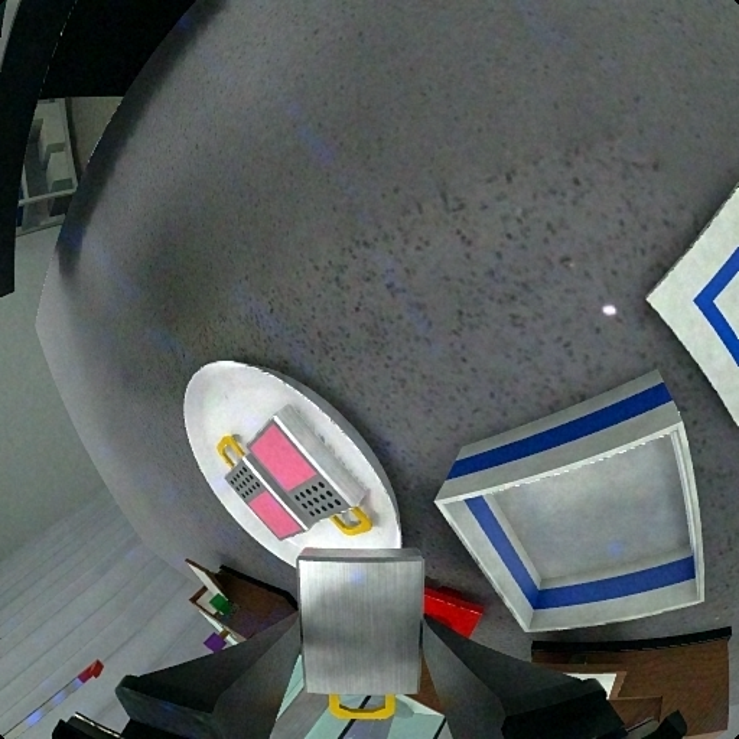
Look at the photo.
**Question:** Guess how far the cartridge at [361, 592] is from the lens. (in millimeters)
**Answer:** Close to 120 mm.

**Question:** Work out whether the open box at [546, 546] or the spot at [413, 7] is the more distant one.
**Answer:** The open box at [546, 546], it's more distant.

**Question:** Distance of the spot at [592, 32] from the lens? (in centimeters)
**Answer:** Depth: 6.6 cm.

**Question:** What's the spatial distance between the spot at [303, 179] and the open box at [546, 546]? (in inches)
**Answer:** Just about 8.5 in.

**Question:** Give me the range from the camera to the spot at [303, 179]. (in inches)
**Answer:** 5.8 in from the camera.

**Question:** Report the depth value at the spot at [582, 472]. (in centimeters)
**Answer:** Somewhere near 13.2 cm.

